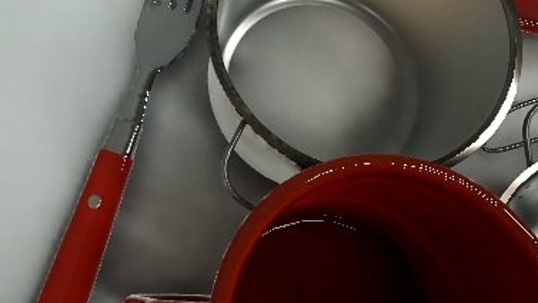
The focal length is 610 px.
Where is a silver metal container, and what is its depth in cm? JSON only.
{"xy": [441, 50], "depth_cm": 22.9}
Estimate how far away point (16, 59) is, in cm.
25.0
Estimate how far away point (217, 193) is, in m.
0.234
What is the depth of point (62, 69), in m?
0.249
